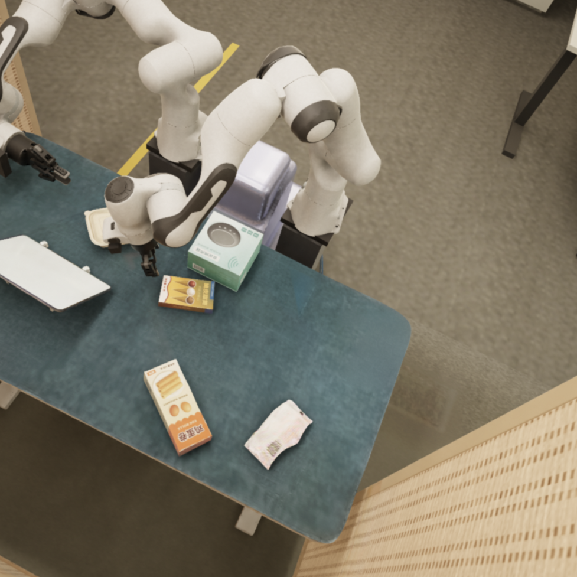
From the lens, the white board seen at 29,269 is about five feet away.
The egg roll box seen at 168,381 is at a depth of five feet.
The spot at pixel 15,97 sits five feet from the camera.
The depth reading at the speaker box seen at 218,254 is five feet.
